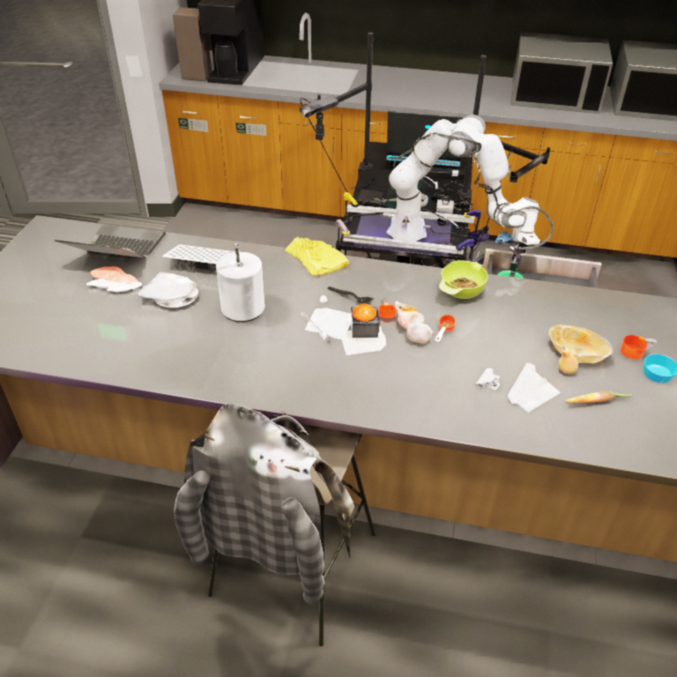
How far from the camera would you say the laptop at [132, 241] is?
1. 158 cm
2. 322 cm
2
how much deeper in the frame is the yellow cloth at [316, 262] than the checked jacket at [232, 487]
1. 72 cm
2. 34 cm
3. 154 cm
4. 16 cm
1
How far from the camera would you say the spot at pixel [245, 576] is?
1. 465 cm
2. 303 cm
3. 1100 cm
4. 715 cm
2
